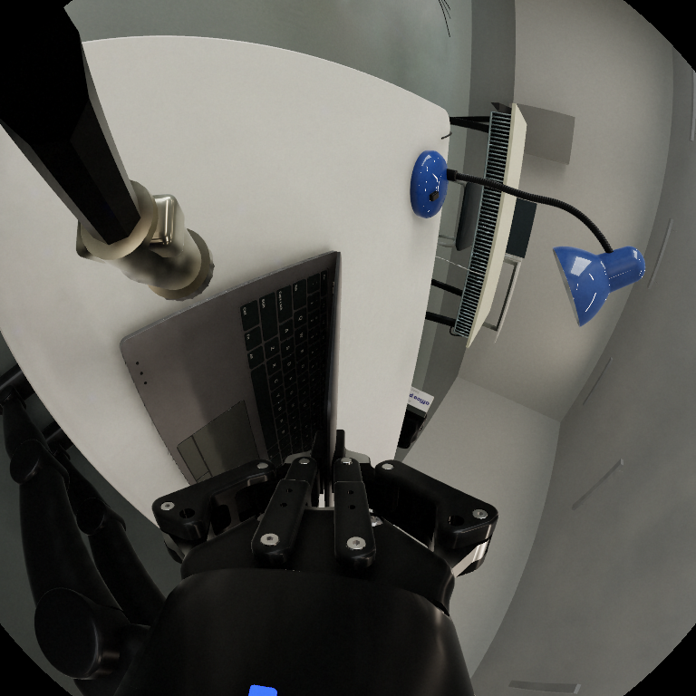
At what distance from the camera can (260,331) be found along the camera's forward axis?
24.2cm

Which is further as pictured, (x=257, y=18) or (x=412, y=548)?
(x=257, y=18)

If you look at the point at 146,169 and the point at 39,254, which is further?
the point at 146,169

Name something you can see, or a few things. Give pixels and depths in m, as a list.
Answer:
- blue desk lamp [611, 271]: 0.278 m
- long cream slab [486, 249]: 1.226 m

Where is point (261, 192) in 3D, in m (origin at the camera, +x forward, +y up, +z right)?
(0.199, 0.114, -0.064)

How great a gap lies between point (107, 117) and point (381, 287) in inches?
14.64

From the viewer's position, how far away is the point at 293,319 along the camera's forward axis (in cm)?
27.3

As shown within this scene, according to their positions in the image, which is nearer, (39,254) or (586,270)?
(39,254)

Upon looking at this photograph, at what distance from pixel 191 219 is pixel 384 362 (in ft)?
1.396

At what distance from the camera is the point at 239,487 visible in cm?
11.2

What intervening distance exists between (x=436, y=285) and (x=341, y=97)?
1861mm

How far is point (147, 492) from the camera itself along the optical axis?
201mm

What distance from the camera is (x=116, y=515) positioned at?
1.637 feet

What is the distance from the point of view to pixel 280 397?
11.76 inches

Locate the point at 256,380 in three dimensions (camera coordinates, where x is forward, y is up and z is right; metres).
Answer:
(0.259, -0.028, -0.081)

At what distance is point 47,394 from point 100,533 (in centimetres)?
59.9

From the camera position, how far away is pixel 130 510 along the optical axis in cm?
95.3

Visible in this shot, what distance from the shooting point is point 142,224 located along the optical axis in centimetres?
2.0
